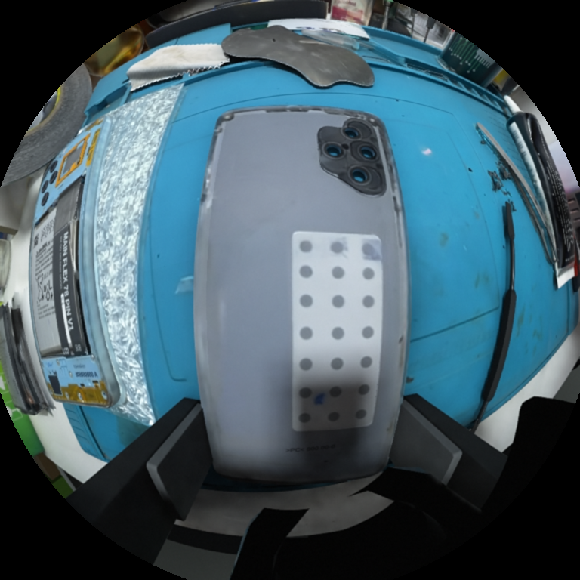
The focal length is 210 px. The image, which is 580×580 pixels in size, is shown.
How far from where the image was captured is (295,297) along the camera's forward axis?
0.06 metres

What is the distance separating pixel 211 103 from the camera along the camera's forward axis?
0.231 ft

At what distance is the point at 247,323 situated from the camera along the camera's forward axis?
64mm

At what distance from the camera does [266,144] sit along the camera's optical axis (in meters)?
0.07

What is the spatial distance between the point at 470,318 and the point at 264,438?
96 millimetres

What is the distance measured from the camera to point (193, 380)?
67 millimetres

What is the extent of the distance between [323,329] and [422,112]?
12.6 cm

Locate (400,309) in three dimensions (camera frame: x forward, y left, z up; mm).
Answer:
(64, -37, -6)

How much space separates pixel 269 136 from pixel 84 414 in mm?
174

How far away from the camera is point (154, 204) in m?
0.07

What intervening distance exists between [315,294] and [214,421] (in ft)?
0.19

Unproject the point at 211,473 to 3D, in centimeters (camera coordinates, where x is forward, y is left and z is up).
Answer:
(6.6, 3.6, -8.4)

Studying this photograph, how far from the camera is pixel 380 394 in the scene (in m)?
0.06

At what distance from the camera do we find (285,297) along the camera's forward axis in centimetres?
6.4

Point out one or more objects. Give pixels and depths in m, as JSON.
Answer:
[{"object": "dark grey wavy sheet", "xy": [328, 57], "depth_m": 0.066}, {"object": "opened blue phone", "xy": [82, 363], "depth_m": 0.055}, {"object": "beige cleaning cloth", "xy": [216, 61], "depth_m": 0.066}, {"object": "grey phone back cover", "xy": [313, 369], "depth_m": 0.063}]
